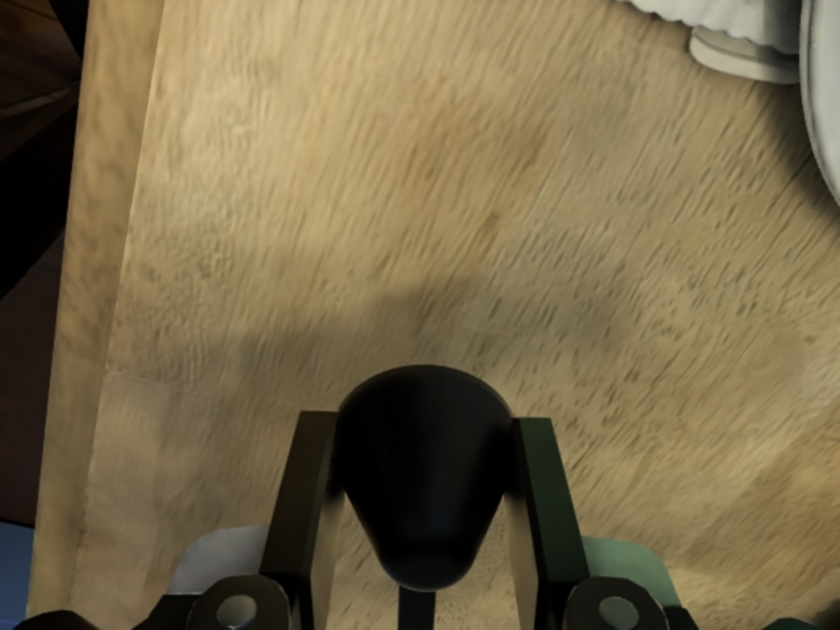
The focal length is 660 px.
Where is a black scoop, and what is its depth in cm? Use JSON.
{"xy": [414, 496], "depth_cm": 10.2}
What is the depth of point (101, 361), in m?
0.201
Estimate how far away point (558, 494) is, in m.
0.099
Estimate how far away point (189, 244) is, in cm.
17.8
